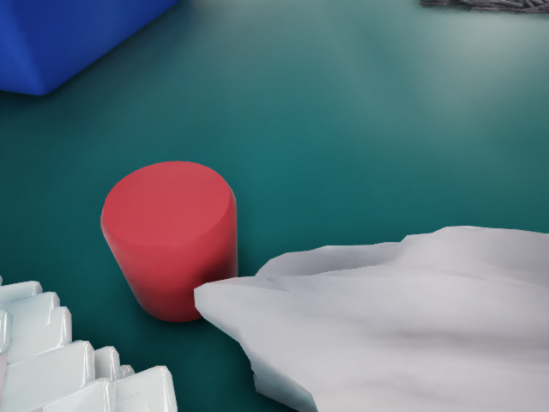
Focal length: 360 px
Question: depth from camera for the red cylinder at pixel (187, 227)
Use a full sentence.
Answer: Measured from the camera, the red cylinder at pixel (187, 227) is 10.7 centimeters away.

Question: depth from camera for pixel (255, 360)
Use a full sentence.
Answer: Measured from the camera, pixel (255, 360) is 9.7 centimeters away.

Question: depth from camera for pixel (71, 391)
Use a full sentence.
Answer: Measured from the camera, pixel (71, 391) is 7.9 centimeters away.

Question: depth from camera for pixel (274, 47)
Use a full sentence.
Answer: Measured from the camera, pixel (274, 47) is 32.9 centimeters away.

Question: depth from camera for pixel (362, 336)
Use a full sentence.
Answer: Measured from the camera, pixel (362, 336) is 8.9 centimeters away.

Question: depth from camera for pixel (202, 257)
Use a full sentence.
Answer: Measured from the camera, pixel (202, 257) is 10.9 centimeters away.

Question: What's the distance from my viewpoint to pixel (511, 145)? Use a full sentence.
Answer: The camera sees pixel (511, 145) at a depth of 22.7 centimeters.

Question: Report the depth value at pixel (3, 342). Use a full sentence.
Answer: In this image, the depth of pixel (3, 342) is roughly 8.5 centimeters.

